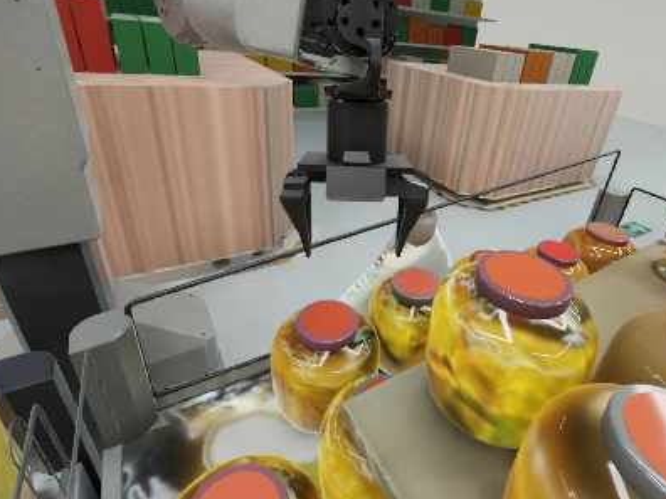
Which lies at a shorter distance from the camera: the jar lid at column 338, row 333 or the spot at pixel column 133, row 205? the jar lid at column 338, row 333
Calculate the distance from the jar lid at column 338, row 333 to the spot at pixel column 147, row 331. around 73.2 centimeters
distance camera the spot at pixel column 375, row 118 around 31.4 centimeters
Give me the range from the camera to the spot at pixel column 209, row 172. around 168.4 centimeters
